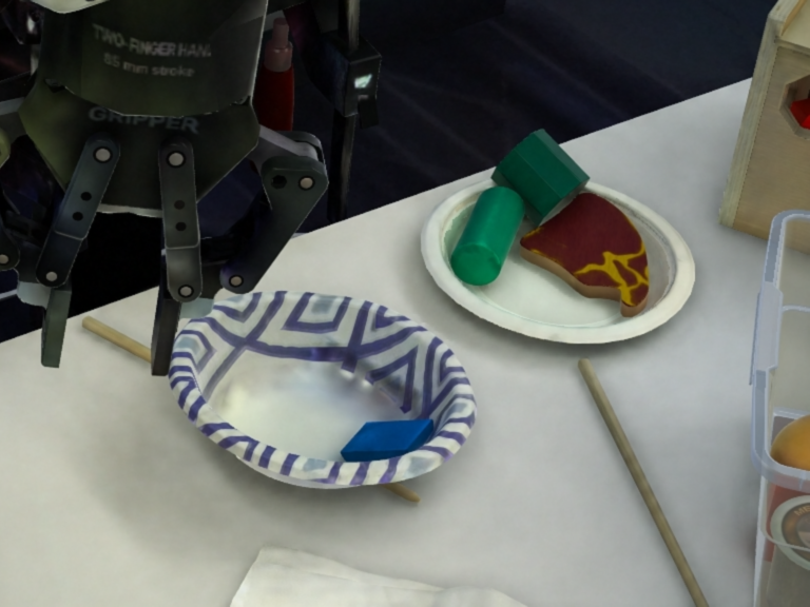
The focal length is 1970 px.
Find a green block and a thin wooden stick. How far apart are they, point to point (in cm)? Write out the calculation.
Green block: pixel (478, 240), depth ≈ 106.7 cm
Thin wooden stick: pixel (129, 345), depth ≈ 102.6 cm
Difference across the image ≈ 19.4 cm
Depth difference = 106.7 - 102.6 = 4.1 cm
Straight-line distance = √(difference across the image² + depth difference²) = √(19.4² + 4.1²) = 19.8 cm
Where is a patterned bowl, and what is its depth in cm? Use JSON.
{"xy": [238, 360], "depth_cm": 100.1}
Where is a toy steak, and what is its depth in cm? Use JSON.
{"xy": [565, 247], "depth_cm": 109.8}
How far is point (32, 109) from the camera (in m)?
0.674
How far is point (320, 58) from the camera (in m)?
1.098
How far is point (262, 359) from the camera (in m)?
1.010
